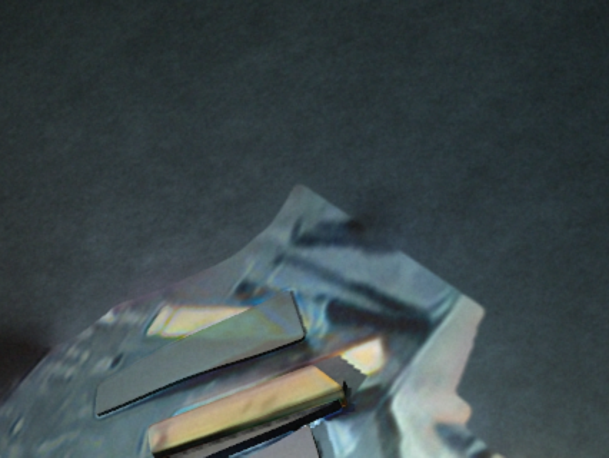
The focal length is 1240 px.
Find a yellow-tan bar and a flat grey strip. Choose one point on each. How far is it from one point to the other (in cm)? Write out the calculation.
Yellow-tan bar: pixel (229, 421), depth ≈ 73.0 cm
Flat grey strip: pixel (162, 372), depth ≈ 79.5 cm
Offset in the image plane ≈ 4.9 cm
Depth offset = 79.5 - 73.0 = 6.5 cm
Distance = √(offset in the image plane² + depth offset²) = √(4.9² + 6.5²) = 8.1 cm
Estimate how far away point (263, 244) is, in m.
0.86
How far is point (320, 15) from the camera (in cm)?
103.5
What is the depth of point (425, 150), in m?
0.87
